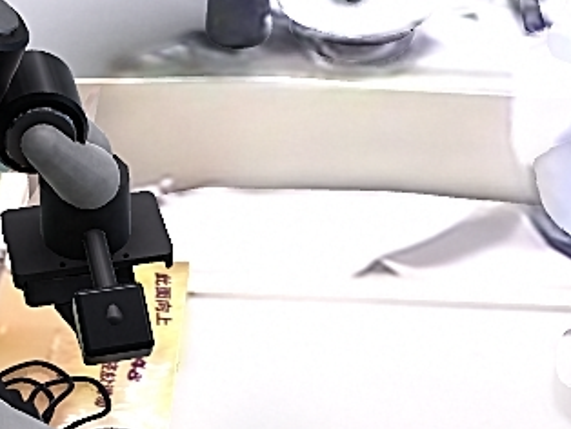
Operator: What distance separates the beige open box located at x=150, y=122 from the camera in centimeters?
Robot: 154 centimeters
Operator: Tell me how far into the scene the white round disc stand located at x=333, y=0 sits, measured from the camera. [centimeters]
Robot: 159 centimeters
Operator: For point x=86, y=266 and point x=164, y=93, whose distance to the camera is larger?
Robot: Point x=164, y=93
